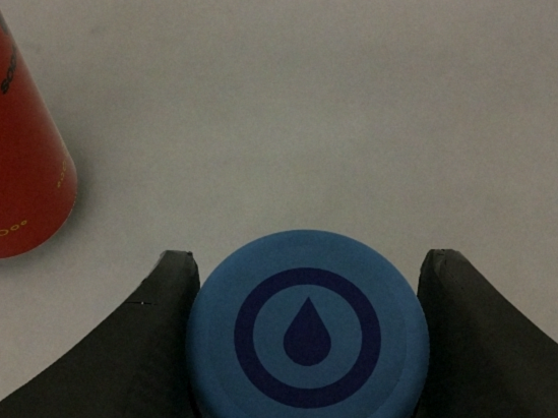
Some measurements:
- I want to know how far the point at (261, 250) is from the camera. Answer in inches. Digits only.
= 4.0
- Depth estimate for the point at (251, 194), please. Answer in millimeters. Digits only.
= 311
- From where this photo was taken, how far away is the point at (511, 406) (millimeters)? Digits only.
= 75
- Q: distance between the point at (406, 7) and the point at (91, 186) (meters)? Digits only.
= 0.161
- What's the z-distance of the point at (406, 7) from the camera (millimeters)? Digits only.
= 354
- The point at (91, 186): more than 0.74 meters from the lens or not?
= No
